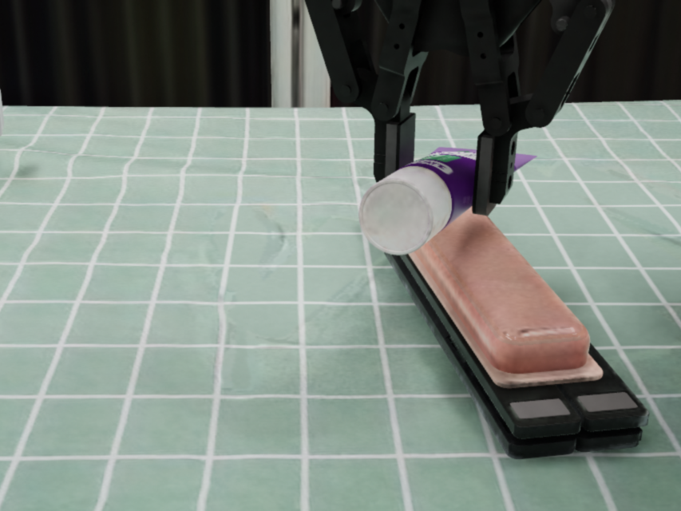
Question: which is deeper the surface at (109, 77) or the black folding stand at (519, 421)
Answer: the surface at (109, 77)

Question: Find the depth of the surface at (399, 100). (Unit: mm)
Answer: 497 millimetres

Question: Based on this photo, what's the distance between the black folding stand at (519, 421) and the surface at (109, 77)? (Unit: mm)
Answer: 815 millimetres

